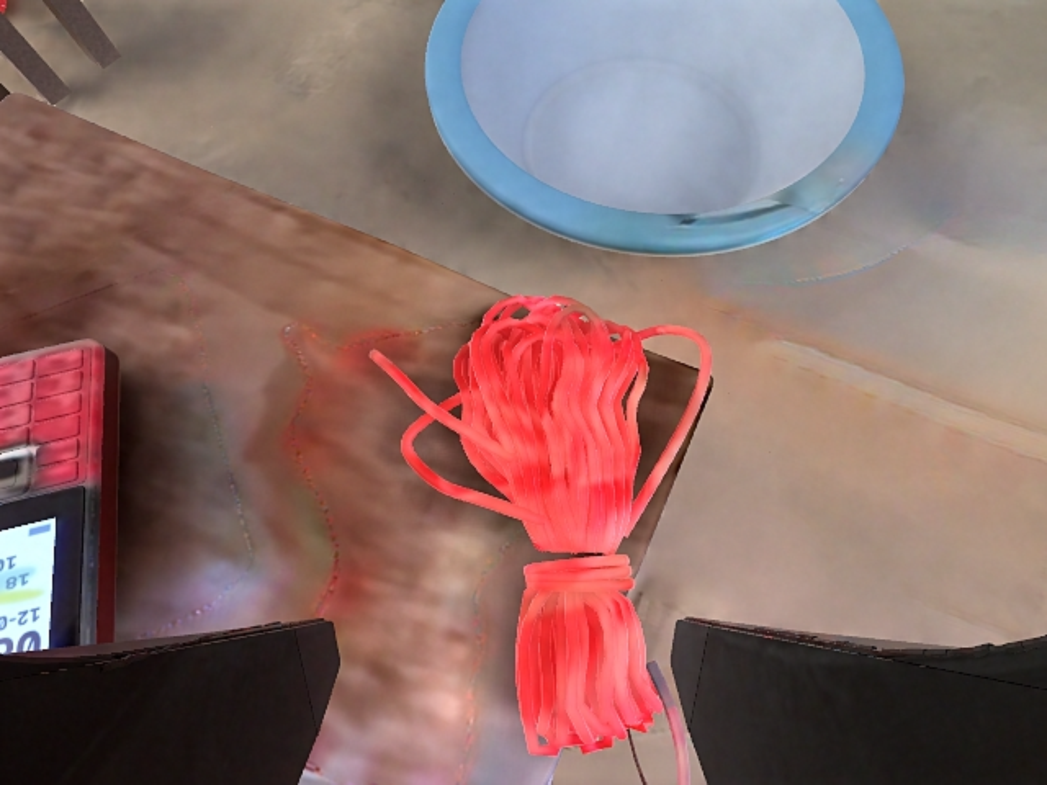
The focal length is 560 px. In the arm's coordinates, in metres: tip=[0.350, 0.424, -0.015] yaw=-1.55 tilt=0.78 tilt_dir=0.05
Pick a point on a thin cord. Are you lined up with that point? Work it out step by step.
Thin cord: pixel (660, 689)
Where the gripper would land, going straight down: (516, 613)
Offset right in the image ~ 0.040 m
Offset up in the image ~ -0.019 m
Image right, in the arm's axes = (cos(yaw), sin(yaw)) = (cos(-1.55), sin(-1.55)) = (0.021, -1.000)
Image up, in the arm's axes = (-sin(yaw), cos(yaw)) = (1.000, 0.021)
Move = offset right * image right + offset up * image up = 0.040 * (0.021, -1.000) + (-0.019) * (1.000, 0.021) = (-0.018, -0.040) m
Target = tip + move = (0.350, 0.424) + (-0.018, -0.040) = (0.332, 0.384) m
Distance to move = sqrt((-0.018)**2 + (-0.040)**2) = 0.044 m
Lined up (within 0.02 m)? 0.044 >= 0.02, so no
